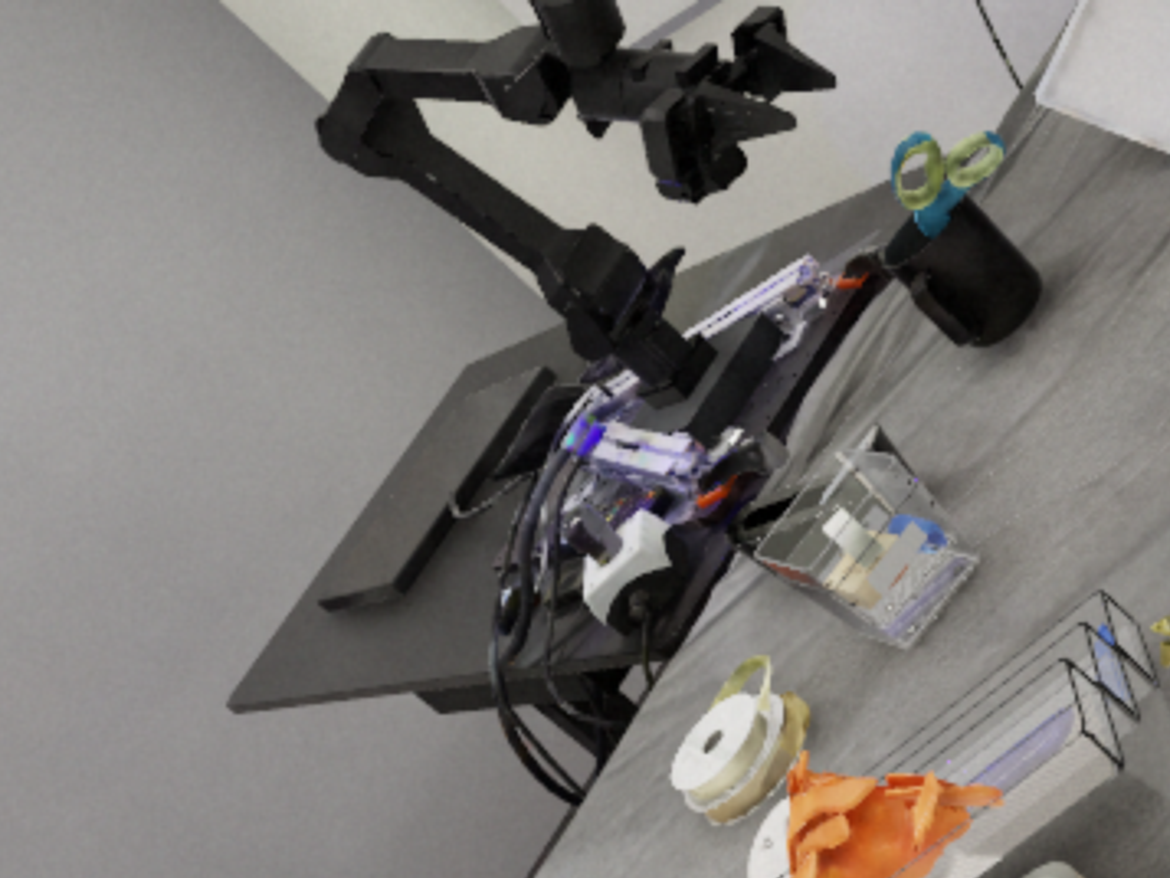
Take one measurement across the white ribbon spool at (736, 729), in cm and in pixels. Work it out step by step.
Physical size ≈ 10.3 cm
Endpoints: (688, 798), (770, 683)
Size in pixels = √((770 - 688)² + (798 - 683)²) = 141 px
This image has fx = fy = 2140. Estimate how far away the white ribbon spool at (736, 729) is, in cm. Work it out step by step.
Distance = focal length · physical size / size in pixels = 2140 · 10.3 / 141 = 156.3 cm
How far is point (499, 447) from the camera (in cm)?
254.1
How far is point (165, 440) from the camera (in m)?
3.354
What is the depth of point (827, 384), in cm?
183.6
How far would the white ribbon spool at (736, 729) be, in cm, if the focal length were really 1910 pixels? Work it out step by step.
Distance = focal length · physical size / size in pixels = 1910 · 10.3 / 141 = 139.5 cm
